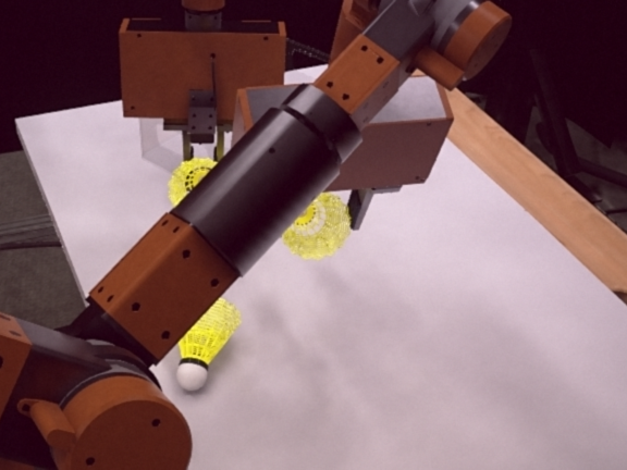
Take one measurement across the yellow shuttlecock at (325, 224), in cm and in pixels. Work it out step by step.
Physical span: about 6.1 cm
Edge pixels: (298, 254), (345, 204)
Apparent span = sqrt((345 - 298)^2 + (254 - 204)^2) = 69 px
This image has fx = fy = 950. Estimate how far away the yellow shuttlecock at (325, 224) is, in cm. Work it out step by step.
Depth = focal length * physical span / apparent span = 950 * 6.1 / 69 = 84.0 cm
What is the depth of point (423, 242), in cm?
102.0
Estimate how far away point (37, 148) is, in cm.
115.2
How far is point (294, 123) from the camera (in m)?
0.54
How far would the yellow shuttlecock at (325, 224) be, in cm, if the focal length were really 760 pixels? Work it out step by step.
Depth = focal length * physical span / apparent span = 760 * 6.1 / 69 = 67.2 cm
